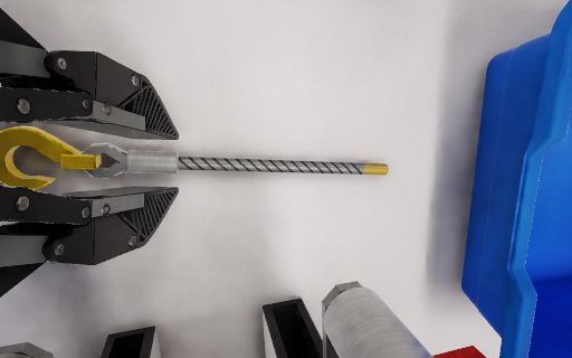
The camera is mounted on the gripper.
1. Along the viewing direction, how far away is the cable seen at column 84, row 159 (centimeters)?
18.6 centimeters
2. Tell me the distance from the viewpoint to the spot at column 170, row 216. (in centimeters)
21.9 centimeters
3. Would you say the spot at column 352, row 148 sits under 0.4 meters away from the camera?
yes
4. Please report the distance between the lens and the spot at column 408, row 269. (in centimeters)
27.3 centimeters
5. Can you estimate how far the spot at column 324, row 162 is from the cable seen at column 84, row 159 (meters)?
0.141 meters
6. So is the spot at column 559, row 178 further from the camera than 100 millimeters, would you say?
yes
